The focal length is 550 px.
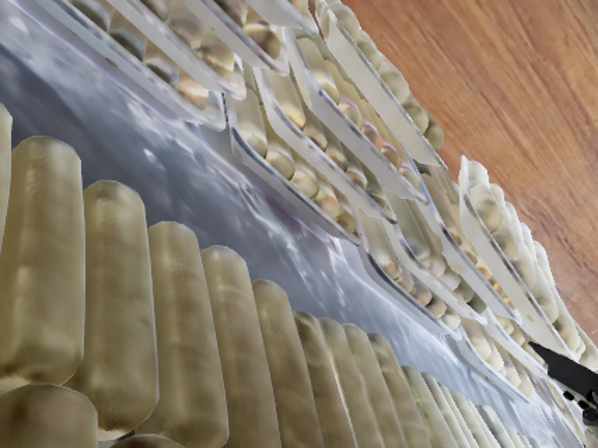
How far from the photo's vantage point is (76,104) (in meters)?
0.262

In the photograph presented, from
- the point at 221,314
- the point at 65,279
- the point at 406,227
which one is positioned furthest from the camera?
the point at 406,227

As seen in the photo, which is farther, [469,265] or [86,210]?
[469,265]

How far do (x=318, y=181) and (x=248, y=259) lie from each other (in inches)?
4.84

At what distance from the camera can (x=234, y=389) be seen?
18.0 cm

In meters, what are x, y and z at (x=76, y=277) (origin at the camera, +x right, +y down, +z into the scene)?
(-0.063, 0.015, 0.156)

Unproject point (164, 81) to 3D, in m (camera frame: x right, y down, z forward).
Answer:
(-0.074, -0.078, 0.303)

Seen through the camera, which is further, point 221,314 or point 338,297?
point 338,297

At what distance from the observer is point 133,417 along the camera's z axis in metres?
0.147

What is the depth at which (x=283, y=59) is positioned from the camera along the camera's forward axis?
1.041 ft

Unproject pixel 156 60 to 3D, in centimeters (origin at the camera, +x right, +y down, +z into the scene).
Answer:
(-7.9, -9.1, 30.7)

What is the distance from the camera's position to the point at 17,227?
15.9 centimetres

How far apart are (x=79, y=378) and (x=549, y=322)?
0.315 meters

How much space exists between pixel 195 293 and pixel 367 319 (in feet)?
0.700

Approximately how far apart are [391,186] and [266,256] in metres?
0.121

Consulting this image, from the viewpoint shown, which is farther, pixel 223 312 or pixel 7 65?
pixel 7 65

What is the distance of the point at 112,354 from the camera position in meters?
0.149

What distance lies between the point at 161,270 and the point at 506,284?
0.263 meters

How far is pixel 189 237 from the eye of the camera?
21.6 cm

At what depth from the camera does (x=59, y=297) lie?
0.146m

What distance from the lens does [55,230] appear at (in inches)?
6.36

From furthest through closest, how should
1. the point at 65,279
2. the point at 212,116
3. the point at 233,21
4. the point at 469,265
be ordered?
the point at 469,265
the point at 212,116
the point at 233,21
the point at 65,279

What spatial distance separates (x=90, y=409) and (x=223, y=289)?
8.5cm
